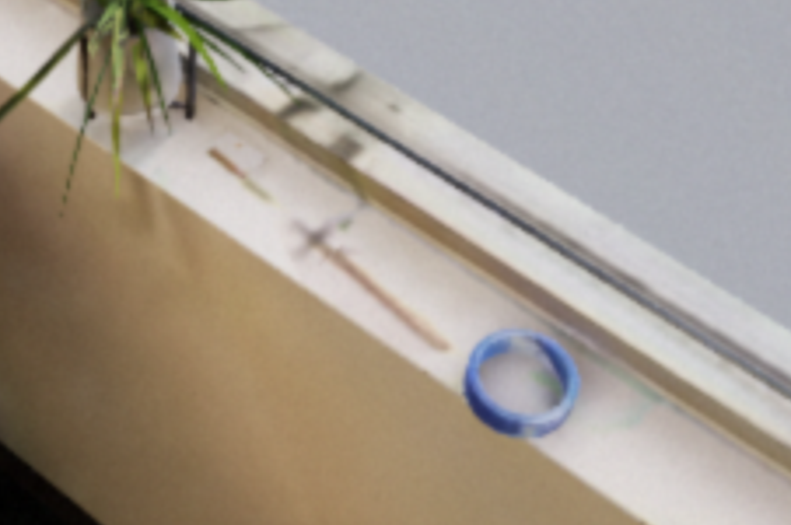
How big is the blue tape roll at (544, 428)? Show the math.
True size ≈ 9.7 cm
Opposite edges: (465, 365), (573, 401)
Size in the image = √((573 − 465)² + (401 − 365)²) = 114 px
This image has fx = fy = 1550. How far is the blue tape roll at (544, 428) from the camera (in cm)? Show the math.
Distance from the camera = focal length × true size / size in the image = 1550 × 9.7 / 114 = 131.9 cm
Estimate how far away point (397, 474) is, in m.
1.476
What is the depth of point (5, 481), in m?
2.174
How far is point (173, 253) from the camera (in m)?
1.513
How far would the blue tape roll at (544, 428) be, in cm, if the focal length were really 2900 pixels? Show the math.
Distance from the camera = focal length × true size / size in the image = 2900 × 9.7 / 114 = 246.8 cm
